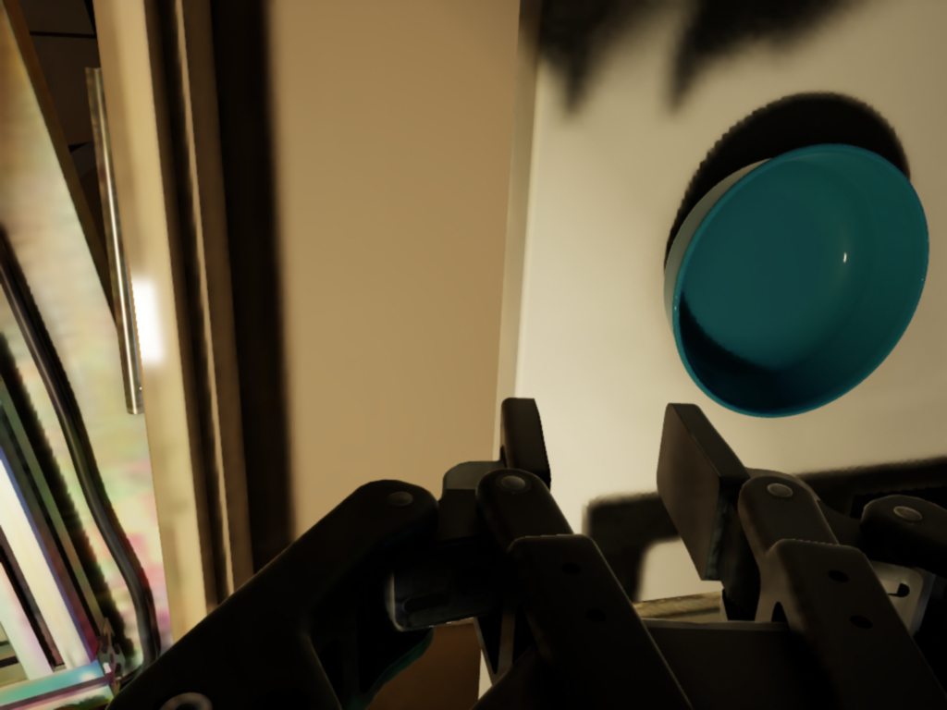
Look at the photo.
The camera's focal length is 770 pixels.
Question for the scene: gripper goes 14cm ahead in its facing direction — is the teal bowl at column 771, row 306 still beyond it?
Yep
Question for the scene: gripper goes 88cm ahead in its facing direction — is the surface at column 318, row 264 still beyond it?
Nope
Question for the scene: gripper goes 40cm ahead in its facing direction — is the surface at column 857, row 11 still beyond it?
Nope
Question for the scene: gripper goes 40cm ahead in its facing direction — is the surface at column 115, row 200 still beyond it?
Nope
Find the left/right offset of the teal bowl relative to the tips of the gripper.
It comes to 12cm right.
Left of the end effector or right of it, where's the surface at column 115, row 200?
I'd say left.
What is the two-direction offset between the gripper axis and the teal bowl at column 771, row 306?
Go 12cm right and 2cm down.
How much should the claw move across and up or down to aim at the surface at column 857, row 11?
Translate 14cm right and 10cm up.
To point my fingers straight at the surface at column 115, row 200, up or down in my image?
In the picture, up.
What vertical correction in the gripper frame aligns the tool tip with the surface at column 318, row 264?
Move the gripper 4cm down.
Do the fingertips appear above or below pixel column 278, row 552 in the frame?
In the frame, the fingertips are above pixel column 278, row 552.
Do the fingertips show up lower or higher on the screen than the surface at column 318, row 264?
In the photo, the fingertips appear lower than the surface at column 318, row 264.
